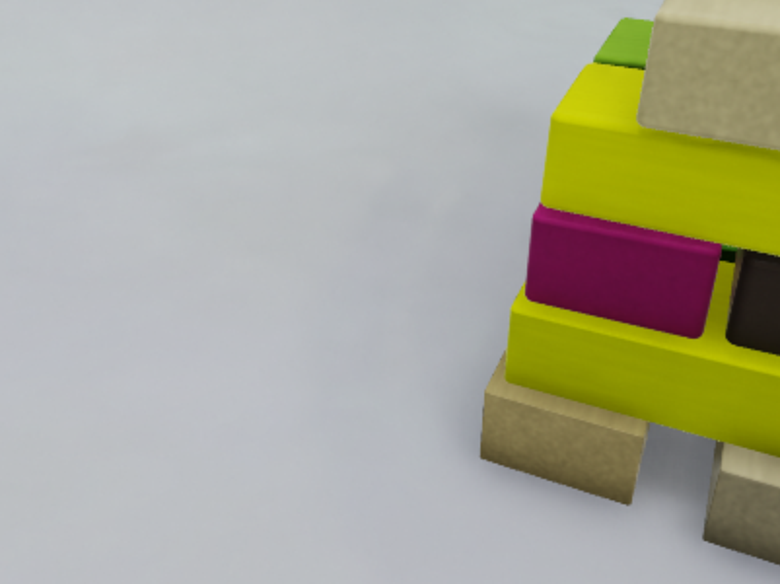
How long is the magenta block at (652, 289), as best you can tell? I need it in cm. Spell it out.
three centimetres
